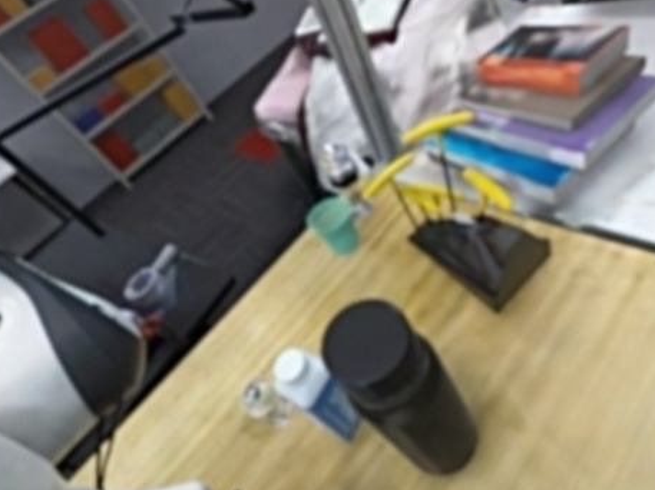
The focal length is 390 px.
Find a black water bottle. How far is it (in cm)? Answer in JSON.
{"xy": [449, 430], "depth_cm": 34.7}
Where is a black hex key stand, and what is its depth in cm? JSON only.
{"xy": [490, 271], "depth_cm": 48.8}
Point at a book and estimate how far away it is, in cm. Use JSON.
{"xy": [541, 66], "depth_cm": 62.6}
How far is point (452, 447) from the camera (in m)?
0.367
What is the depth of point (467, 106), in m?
0.748
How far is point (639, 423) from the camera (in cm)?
38.0
